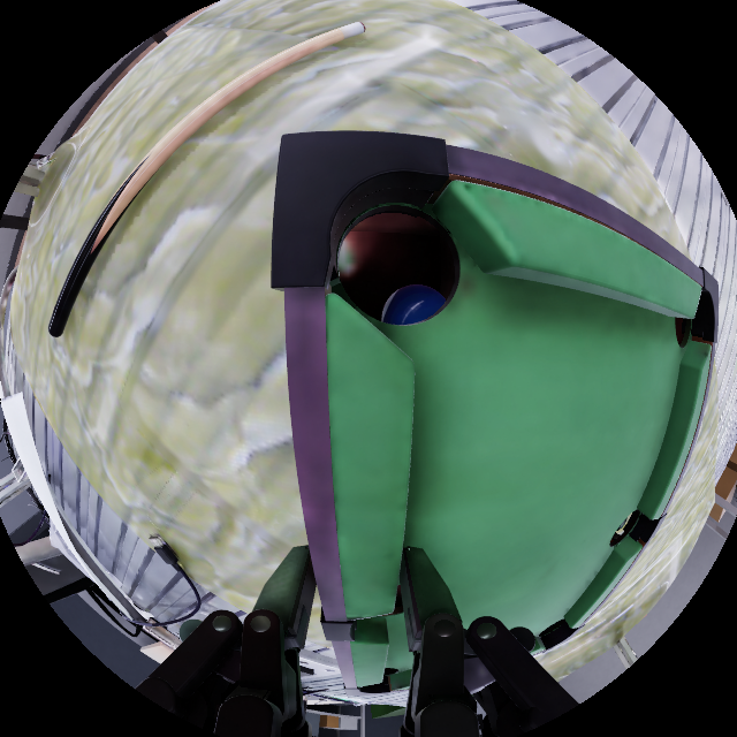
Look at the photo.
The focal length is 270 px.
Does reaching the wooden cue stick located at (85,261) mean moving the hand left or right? left
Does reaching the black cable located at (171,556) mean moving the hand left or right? left
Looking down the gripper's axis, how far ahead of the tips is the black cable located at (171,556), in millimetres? 59 mm
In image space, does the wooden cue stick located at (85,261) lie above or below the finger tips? above
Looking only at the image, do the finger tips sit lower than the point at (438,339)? yes
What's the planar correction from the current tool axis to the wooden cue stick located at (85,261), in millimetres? left: 202 mm, then up: 144 mm
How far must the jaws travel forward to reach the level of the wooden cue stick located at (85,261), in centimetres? 5.2 cm
